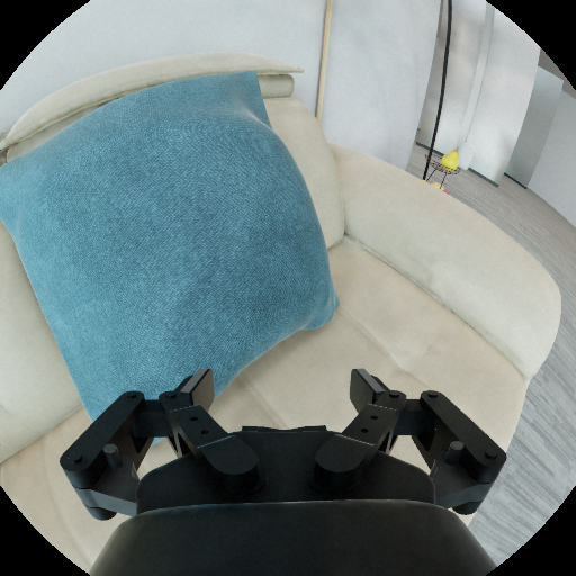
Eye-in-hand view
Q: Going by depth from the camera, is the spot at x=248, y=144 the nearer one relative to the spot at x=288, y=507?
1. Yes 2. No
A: 2. No
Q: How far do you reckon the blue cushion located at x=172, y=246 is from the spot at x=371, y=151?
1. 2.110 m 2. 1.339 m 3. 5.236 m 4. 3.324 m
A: 2. 1.339 m
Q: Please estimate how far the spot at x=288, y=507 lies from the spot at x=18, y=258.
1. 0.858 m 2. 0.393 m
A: 2. 0.393 m
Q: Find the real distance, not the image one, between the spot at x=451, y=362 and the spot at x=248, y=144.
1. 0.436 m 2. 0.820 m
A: 1. 0.436 m
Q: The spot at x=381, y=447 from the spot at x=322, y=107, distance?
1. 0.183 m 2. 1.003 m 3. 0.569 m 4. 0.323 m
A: 2. 1.003 m
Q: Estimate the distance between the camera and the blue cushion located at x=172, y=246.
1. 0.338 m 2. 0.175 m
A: 2. 0.175 m
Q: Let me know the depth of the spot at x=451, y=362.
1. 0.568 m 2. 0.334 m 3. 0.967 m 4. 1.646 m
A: 2. 0.334 m
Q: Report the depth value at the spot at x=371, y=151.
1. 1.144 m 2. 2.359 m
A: 1. 1.144 m
